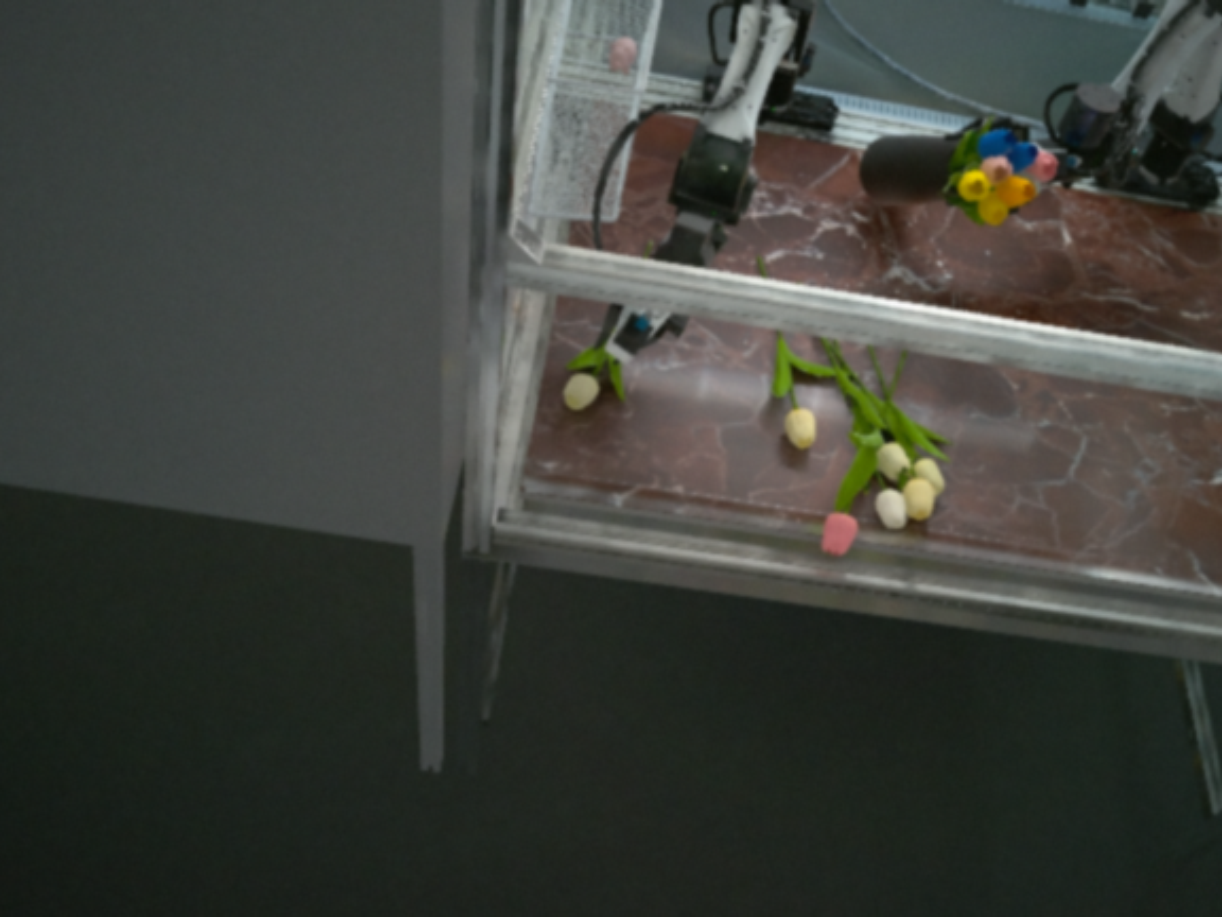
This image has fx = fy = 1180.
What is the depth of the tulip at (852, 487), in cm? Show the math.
Physical size ≈ 14.1 cm
Opposite edges: (834, 556), (866, 435)
Size in the image = sqrt((866 - 834)^2 + (556 - 435)^2) = 125 px
Depth = focal length * physical size / size in the image = 1180 * 14.1 / 125 = 133.1 cm
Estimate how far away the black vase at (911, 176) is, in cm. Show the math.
Physical size ≈ 9.3 cm
Opposite edges: (911, 134), (911, 205)
Size in the image = 205 - 134 = 71 px
Depth = focal length * physical size / size in the image = 1180 * 9.3 / 71 = 154.6 cm
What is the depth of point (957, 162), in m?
1.473
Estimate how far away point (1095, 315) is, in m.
1.640
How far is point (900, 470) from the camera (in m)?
1.382
